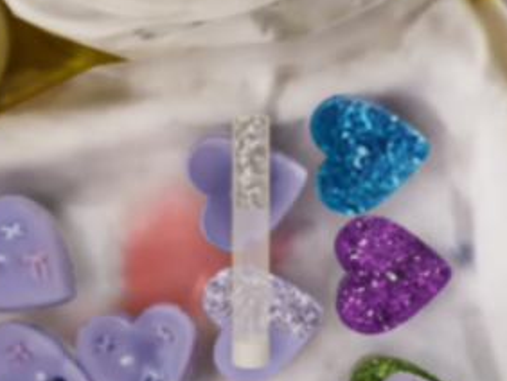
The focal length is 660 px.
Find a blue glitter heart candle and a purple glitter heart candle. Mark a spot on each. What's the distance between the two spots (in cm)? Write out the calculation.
Blue glitter heart candle: at (369, 150), depth ~ 20.9 cm
Purple glitter heart candle: at (385, 252), depth ~ 21.0 cm
Gap in the image plane ~ 3.3 cm
Depth gap = 21.0 - 20.9 = 0.1 cm
Distance = sqrt(gap in the image plane**2 + depth gap**2) = sqrt(3.3**2 + 0.1**2) = 3.3 cm
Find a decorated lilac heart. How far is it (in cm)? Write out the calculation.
Pixel: (17, 241)
Edges: (1, 197), (20, 312)
Size in pixels = sqrt((20 - 1)**2 + (312 - 197)**2) = 117 px
Real size ~ 3.7 cm
Depth = focal length * real size / size in pixels = 660 * 3.7 / 117 = 20.9 cm
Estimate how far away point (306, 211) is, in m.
0.22
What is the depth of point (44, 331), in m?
0.21
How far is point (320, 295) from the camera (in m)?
0.22
